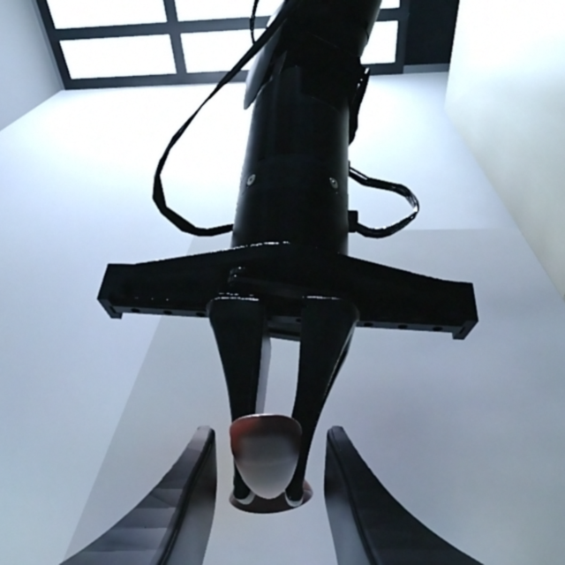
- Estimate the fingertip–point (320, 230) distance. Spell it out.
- ninety-six millimetres
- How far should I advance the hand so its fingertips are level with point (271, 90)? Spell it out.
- one hundred forty-nine millimetres
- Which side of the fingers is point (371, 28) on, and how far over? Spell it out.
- fifty-eight millimetres right
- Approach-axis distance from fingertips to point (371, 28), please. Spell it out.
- one hundred ninety millimetres
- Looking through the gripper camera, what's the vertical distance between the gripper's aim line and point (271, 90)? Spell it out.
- one hundred sixteen millimetres up
